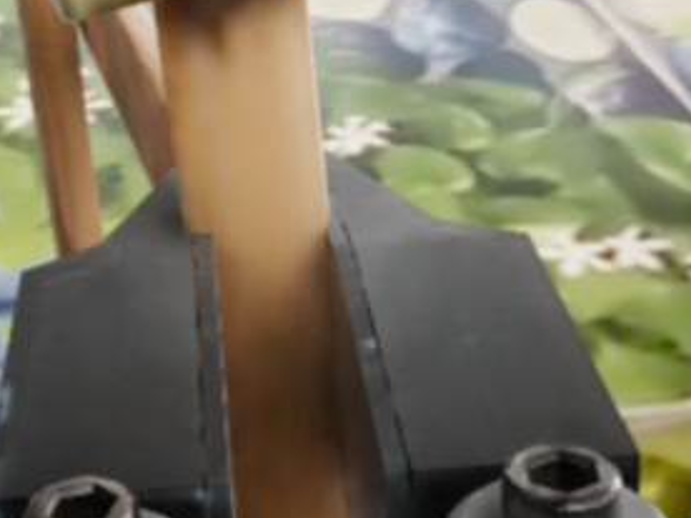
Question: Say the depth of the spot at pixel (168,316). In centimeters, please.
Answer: 9.4 cm

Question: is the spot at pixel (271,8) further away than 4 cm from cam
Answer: yes

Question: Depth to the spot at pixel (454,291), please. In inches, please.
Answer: 3.8 in

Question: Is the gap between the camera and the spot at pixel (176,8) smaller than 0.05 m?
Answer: no

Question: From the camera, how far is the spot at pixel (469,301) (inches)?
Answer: 3.7 in

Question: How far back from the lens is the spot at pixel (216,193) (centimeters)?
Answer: 10.5 cm

